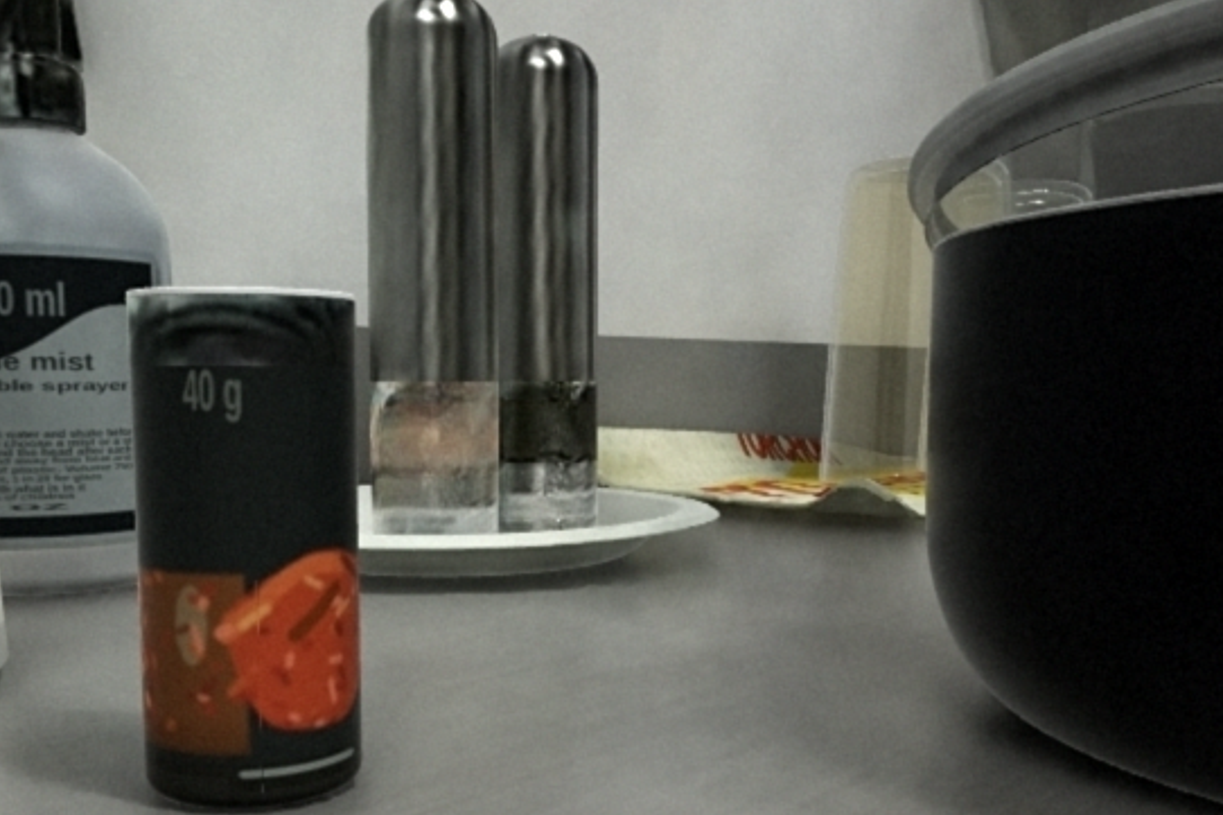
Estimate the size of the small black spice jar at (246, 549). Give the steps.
Real size ≈ 7.6 cm
Edge pixels: (242, 366), (252, 807)
Size in pixels = √((252 − 242)² + (807 − 366)²) = 441 px
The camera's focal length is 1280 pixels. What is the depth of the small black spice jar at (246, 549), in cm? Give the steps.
Distance from the camera = focal length × real size / size in pixels = 1280 × 7.6 / 441 = 22.1 cm
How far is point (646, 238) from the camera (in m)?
0.859
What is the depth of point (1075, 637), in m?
0.232
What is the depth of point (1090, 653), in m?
0.229
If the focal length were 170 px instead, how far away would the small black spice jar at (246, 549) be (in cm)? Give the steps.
Distance from the camera = focal length × real size / size in pixels = 170 × 7.6 / 441 = 2.9 cm
